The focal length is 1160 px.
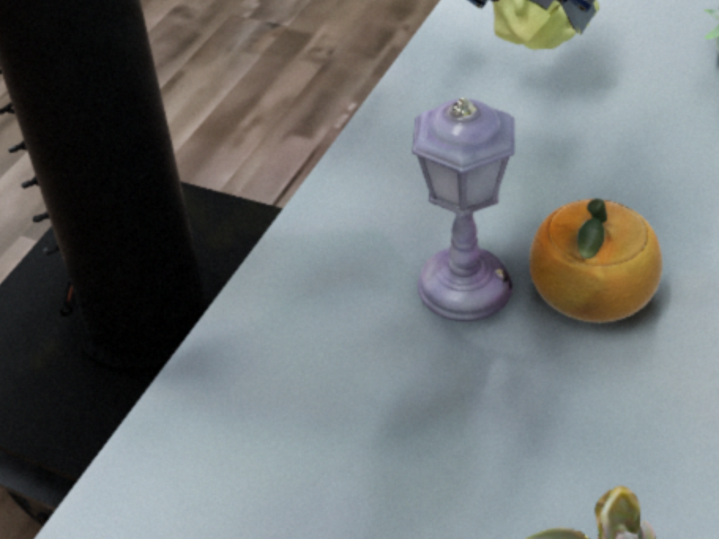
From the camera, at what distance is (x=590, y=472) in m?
0.843

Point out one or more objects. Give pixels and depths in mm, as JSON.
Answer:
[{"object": "purple lantern lamp", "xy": [458, 158], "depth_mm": 827}, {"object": "orange jar", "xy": [637, 282], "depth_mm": 901}]

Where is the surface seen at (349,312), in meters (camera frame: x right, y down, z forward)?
(-0.010, 0.035, 0.959)

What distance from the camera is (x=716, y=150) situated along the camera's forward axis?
1.069 meters

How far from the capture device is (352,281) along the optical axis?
3.226ft

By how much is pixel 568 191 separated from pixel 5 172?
1.549m

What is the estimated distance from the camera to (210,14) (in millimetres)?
2649

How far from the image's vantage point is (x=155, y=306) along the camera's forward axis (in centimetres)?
136.8

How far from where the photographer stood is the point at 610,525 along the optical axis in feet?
2.368

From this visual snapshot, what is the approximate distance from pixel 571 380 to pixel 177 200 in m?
0.580

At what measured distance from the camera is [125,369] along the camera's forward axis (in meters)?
1.413

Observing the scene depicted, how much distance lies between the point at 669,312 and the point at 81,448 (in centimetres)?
71.6

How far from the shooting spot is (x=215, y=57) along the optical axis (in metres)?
2.527

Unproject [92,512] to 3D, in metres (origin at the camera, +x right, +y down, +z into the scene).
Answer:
(-0.193, 0.175, 0.839)
